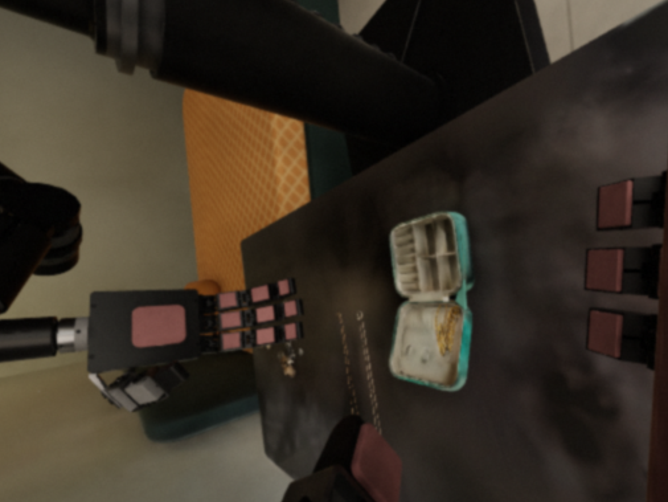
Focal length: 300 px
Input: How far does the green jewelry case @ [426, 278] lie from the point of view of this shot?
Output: Approximately 367 mm
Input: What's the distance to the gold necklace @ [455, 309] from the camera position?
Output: Approximately 324 mm
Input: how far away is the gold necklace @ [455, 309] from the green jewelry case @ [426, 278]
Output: Approximately 56 mm
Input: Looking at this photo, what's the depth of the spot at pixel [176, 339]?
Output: Approximately 451 mm
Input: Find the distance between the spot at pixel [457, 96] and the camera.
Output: Approximately 702 mm
